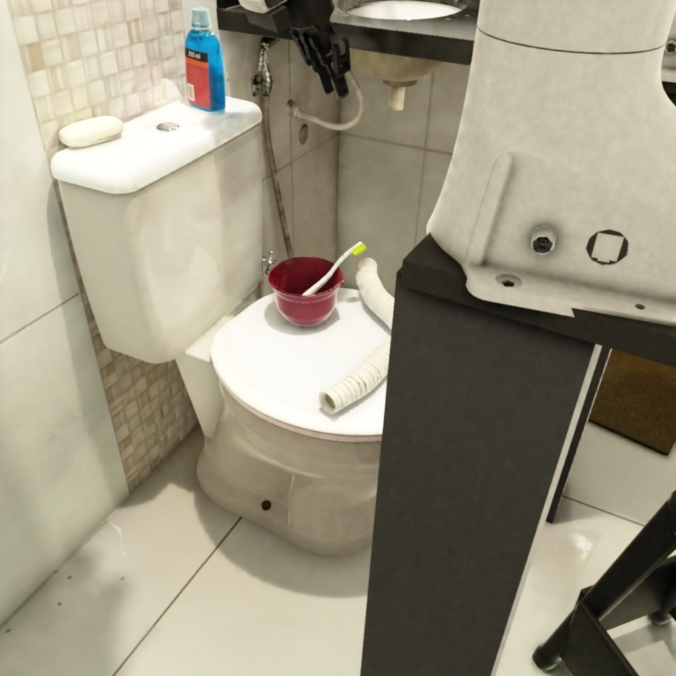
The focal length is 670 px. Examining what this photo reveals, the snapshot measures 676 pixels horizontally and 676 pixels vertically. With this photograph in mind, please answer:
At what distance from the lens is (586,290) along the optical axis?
413 mm

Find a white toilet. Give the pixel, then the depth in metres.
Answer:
[151,281], 1.041 metres

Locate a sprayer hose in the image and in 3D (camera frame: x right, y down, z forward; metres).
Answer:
[265,110], at (-0.154, -0.481, 1.413)

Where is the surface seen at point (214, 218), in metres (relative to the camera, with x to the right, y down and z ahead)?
(-0.212, -0.204, 1.144)

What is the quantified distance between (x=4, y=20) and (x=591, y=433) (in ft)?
4.59

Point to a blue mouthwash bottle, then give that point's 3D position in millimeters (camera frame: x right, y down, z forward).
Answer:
(210,92), at (-213, -408, 1113)

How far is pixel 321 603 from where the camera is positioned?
121.4cm

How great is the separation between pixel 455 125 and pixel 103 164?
97.5 centimetres

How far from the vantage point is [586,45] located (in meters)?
0.36

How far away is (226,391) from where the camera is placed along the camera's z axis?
1140 mm

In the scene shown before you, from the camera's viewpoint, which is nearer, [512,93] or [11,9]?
[512,93]

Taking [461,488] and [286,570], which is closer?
[461,488]

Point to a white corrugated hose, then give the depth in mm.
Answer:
(377,362), 1056 mm

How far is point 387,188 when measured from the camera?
71.67 inches

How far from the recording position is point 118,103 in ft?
3.53

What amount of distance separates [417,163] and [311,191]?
0.28 m

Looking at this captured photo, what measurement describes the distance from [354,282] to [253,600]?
1.06m

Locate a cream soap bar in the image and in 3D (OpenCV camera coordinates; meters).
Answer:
(95, 131), at (-0.357, -0.304, 0.985)

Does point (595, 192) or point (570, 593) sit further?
point (570, 593)

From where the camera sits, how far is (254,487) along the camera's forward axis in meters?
1.37

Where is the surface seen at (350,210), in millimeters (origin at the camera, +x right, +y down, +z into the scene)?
(37, -363, 1912)

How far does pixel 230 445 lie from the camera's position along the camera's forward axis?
133.4 centimetres
